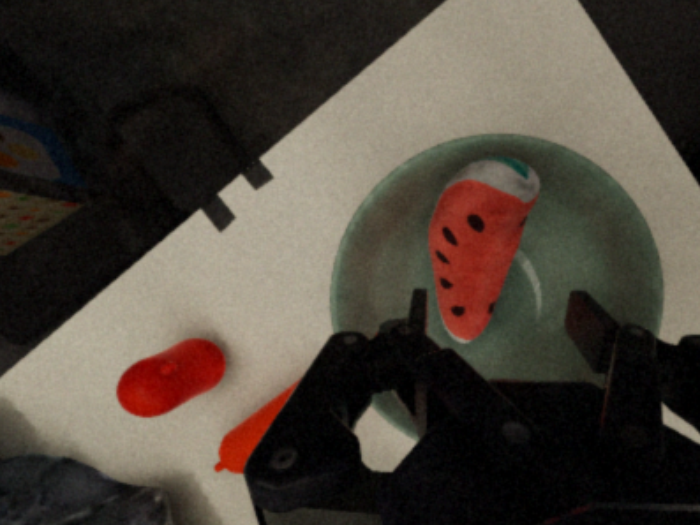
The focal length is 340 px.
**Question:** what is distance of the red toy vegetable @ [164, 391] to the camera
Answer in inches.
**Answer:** 10.1 in.

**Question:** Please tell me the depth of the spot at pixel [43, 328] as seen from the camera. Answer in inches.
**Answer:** 35.3 in.

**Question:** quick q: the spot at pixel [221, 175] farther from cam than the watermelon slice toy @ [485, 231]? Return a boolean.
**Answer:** True

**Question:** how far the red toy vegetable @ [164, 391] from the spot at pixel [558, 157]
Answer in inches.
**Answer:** 10.9 in.

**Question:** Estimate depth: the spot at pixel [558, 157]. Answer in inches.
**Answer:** 5.8 in.

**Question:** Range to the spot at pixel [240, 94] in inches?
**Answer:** 45.3 in.

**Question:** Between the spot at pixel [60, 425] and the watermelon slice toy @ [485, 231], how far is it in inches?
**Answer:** 15.5 in.

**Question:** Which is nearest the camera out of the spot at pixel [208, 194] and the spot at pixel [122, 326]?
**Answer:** The spot at pixel [122, 326].

